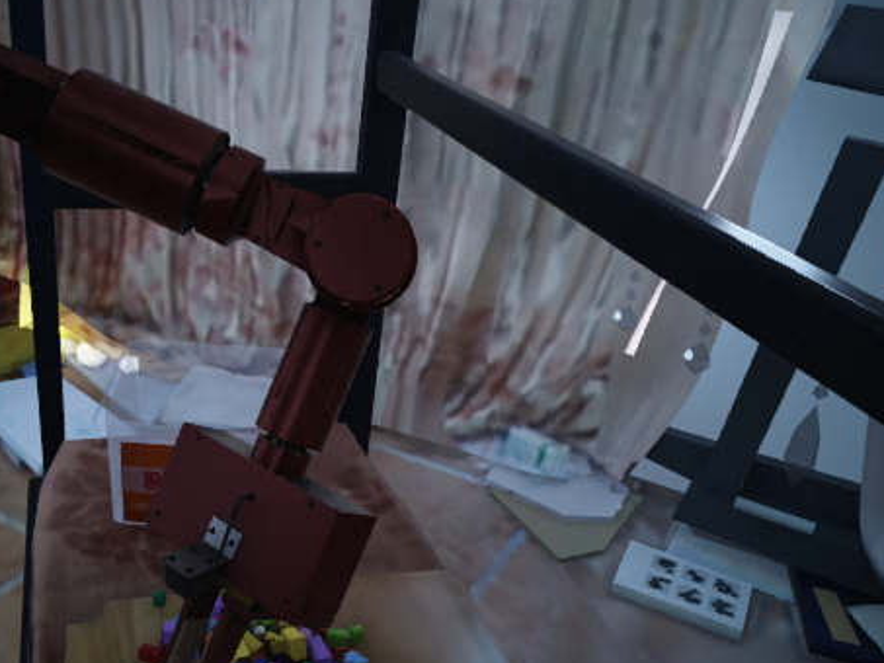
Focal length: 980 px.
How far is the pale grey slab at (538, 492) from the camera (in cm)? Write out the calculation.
Real size: about 23.4 cm
Edges: (492, 486), (622, 503)
Size in pixels = sqrt((622 - 492)^2 + (503 - 486)^2) = 131 px
Depth = focal length * real size / size in pixels = 980 * 23.4 / 131 = 175.1 cm
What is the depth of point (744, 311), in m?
0.41
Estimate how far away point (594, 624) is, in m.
1.51
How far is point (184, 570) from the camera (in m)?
0.58
